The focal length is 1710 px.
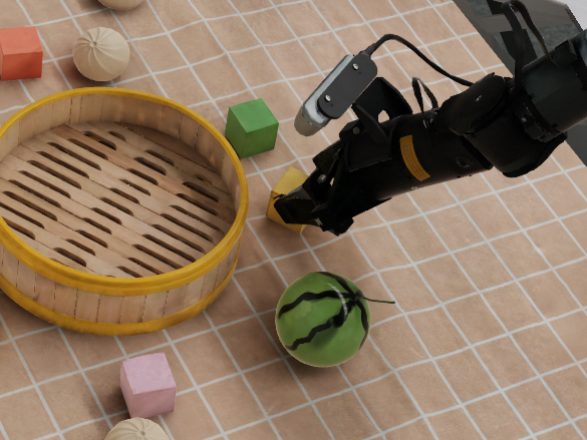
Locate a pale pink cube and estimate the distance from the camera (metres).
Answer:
[154, 378], 1.311 metres

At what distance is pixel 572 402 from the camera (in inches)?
55.32

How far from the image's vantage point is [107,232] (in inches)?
55.78

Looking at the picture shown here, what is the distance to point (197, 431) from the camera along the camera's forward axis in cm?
132.7

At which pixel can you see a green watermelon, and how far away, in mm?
(337, 310), 1334 mm

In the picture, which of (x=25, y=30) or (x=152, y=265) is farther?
(x=25, y=30)

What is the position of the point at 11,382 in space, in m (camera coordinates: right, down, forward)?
(-0.219, 0.127, 1.329)

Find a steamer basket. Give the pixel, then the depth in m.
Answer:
(178, 140), 1.491 m

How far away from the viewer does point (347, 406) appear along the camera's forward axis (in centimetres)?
136.5

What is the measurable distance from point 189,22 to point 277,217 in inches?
10.00

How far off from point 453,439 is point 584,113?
0.945 ft

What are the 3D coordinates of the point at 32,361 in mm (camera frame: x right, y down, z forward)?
(-205, 111, 1344)

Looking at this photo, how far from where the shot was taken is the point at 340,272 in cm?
145.7

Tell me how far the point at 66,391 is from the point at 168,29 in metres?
0.43

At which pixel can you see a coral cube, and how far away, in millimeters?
(28, 50), 1526 millimeters

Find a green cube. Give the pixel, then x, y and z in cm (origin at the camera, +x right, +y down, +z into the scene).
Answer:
(252, 117), at (-3.7, -9.1, 151.7)

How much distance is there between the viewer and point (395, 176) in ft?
4.44

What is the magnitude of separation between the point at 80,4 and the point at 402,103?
40.6 cm

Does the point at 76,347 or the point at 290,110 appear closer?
the point at 76,347

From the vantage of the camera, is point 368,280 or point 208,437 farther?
point 368,280

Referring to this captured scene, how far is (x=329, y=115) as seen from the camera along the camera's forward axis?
1325 mm

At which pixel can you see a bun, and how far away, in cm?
(110, 57), 154.2 cm

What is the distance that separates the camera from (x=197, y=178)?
1467 millimetres
